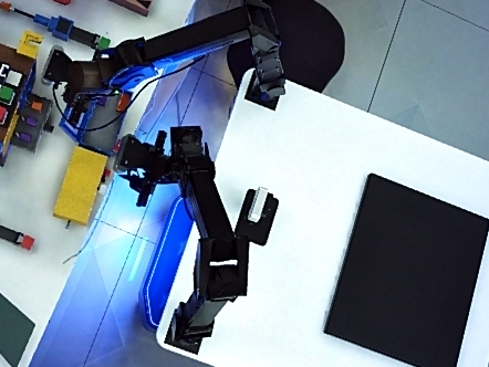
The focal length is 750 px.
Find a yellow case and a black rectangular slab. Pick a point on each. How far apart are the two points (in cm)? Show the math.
Yellow case: pixel (74, 195), depth ≈ 162.3 cm
Black rectangular slab: pixel (411, 238), depth ≈ 175.6 cm
Offset across the image ≈ 77.4 cm
Depth offset = 175.6 − 162.3 = 13.3 cm
Straight-line distance = √(offset across the image² + depth offset²) = √(77.4² + 13.3²) = 78.5 cm
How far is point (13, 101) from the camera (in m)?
1.543
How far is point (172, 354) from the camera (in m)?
2.386
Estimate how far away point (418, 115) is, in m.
2.704
